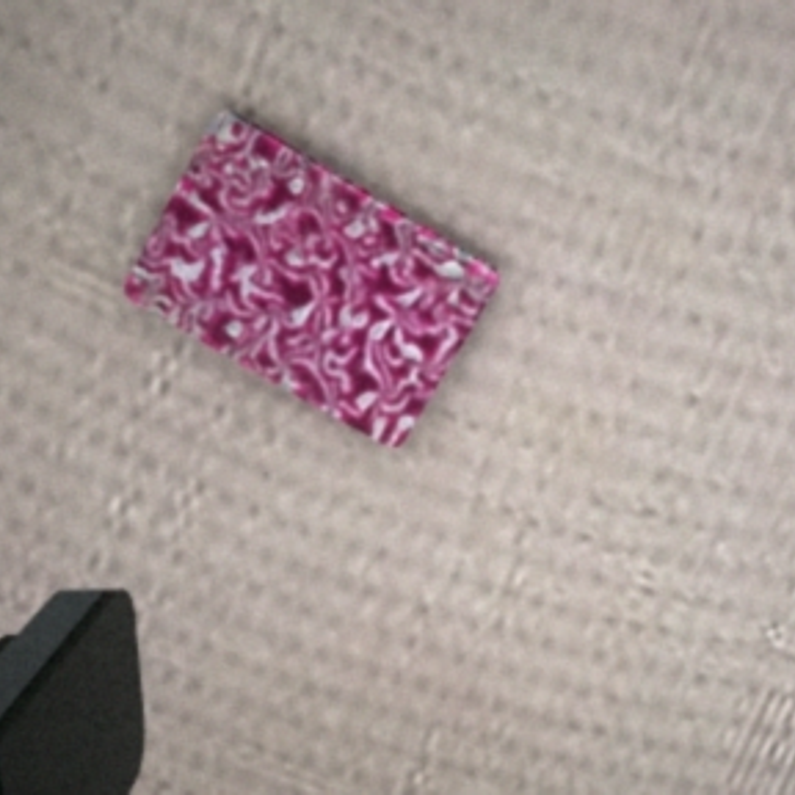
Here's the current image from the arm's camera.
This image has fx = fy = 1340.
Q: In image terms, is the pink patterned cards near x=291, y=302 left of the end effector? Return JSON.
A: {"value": true}
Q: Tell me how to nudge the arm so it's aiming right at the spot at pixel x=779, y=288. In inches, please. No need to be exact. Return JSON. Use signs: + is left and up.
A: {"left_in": -3, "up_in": 0}
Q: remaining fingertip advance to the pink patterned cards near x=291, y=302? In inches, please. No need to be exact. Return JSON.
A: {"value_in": 9}
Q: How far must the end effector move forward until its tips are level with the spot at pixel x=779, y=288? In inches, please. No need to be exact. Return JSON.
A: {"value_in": 9}
